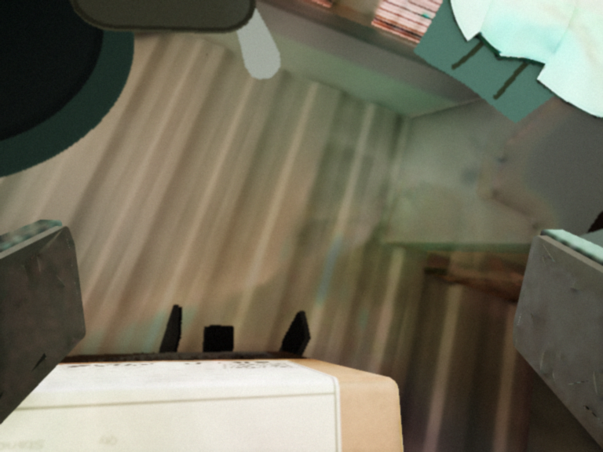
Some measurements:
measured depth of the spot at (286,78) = 221 millimeters
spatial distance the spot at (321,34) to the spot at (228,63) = 59 millimeters
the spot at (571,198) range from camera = 236 millimeters
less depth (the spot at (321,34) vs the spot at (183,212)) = The spot at (183,212)
